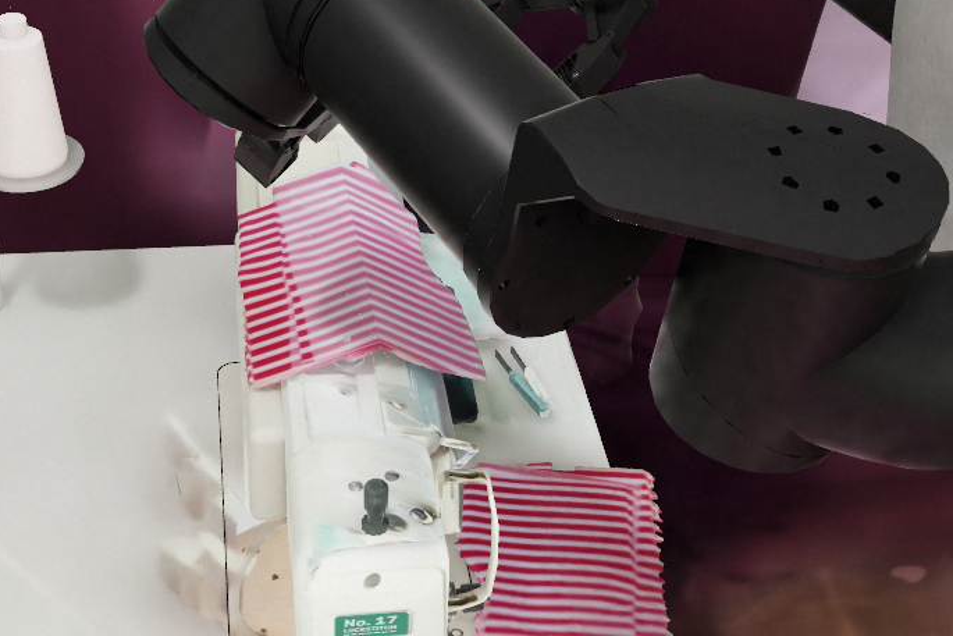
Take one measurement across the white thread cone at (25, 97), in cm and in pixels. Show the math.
Actual size ≈ 13.0 cm
Opposite edges: (25, 15), (25, 178)
Size in the image = 178 − 15 = 163 px
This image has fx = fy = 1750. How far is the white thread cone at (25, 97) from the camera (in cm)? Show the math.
Depth = focal length × actual size / size in the image = 1750 × 13.0 / 163 = 139.6 cm
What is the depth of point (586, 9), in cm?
138.3
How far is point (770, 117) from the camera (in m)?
0.59
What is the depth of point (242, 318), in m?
1.19
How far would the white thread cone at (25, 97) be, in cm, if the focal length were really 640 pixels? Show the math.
Depth = focal length × actual size / size in the image = 640 × 13.0 / 163 = 51.0 cm
